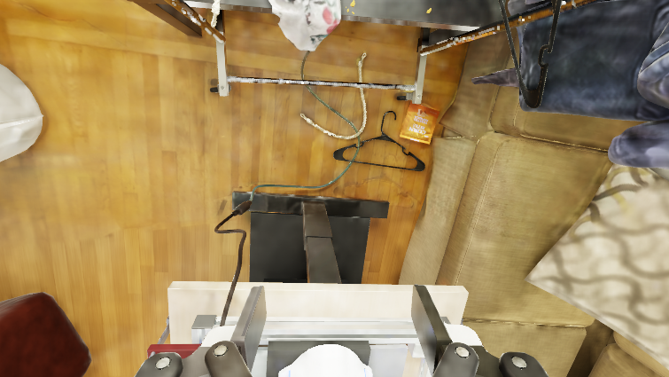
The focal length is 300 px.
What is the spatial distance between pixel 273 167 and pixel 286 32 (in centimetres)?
58.2

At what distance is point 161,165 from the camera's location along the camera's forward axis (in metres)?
1.197

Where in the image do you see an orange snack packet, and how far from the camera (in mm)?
(423, 121), 1243 mm

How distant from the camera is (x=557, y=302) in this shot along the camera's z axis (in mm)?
1047

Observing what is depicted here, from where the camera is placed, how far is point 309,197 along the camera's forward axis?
1.191 meters

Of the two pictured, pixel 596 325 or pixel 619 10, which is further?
pixel 596 325

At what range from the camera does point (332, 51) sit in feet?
3.764

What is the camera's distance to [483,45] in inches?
42.47

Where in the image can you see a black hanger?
(531, 97)

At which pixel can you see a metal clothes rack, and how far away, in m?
(419, 76), 1.105 m

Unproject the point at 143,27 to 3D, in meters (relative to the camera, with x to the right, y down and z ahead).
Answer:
(-0.668, -0.566, 1.053)

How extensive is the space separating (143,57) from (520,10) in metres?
1.179

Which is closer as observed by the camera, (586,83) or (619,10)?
(619,10)

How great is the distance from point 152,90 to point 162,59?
0.116 m

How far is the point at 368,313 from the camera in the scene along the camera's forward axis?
2.099 ft

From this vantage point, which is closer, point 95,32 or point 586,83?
point 586,83

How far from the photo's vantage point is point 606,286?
2.886ft

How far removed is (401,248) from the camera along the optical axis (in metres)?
1.442

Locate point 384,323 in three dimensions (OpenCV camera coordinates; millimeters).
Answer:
(107, 290, 643)

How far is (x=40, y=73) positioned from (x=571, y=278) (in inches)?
74.00
